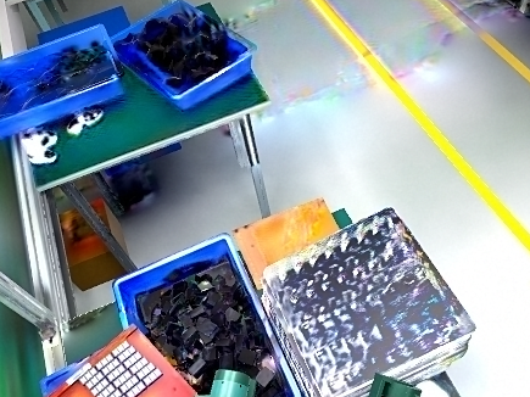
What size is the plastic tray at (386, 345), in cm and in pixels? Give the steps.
Real size: about 35.5 cm
Edges: (293, 337), (436, 266)
Size in pixels = sqrt((436 - 293)^2 + (337 - 266)^2) = 160 px
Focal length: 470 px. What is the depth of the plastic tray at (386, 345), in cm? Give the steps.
Depth = focal length * real size / size in pixels = 470 * 35.5 / 160 = 104.3 cm
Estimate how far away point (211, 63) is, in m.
1.714
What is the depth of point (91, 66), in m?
1.850
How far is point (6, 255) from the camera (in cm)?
148.9
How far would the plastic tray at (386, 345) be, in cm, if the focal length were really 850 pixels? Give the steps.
Depth = focal length * real size / size in pixels = 850 * 35.5 / 160 = 188.6 cm
